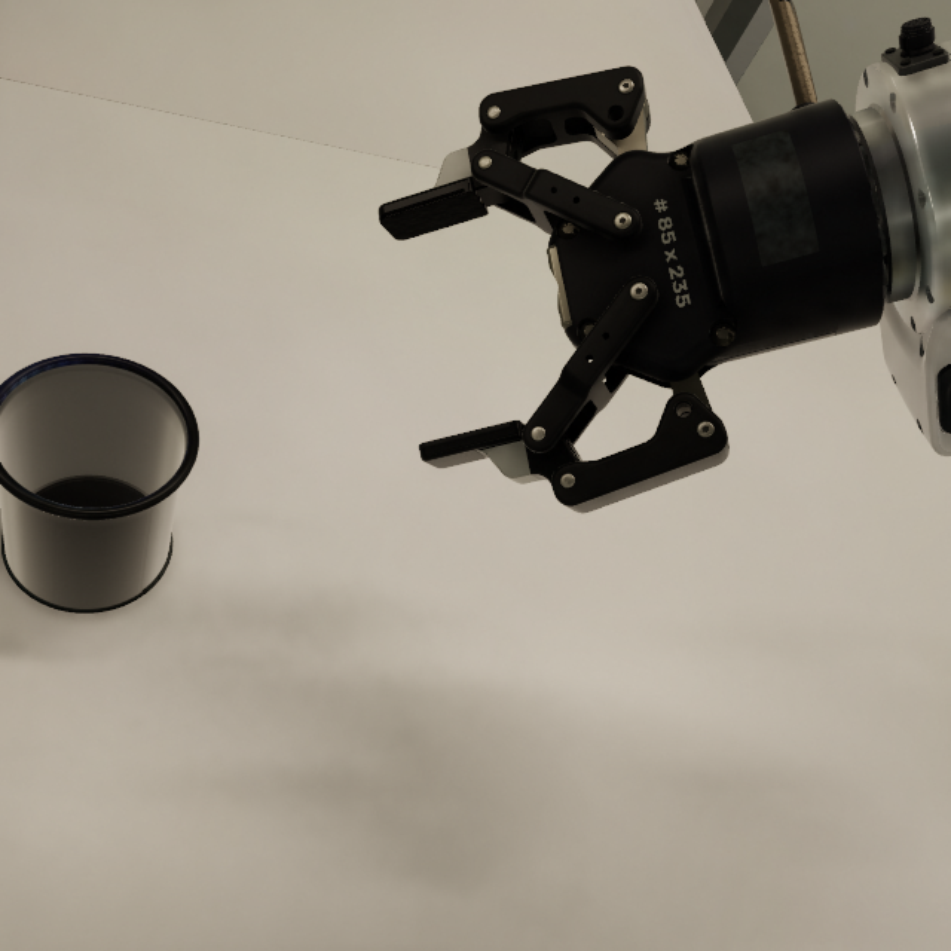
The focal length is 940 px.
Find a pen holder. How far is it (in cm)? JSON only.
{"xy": [109, 526], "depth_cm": 41.7}
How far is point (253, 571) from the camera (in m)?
0.520
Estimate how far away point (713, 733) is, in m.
0.561
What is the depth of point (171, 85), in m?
0.732
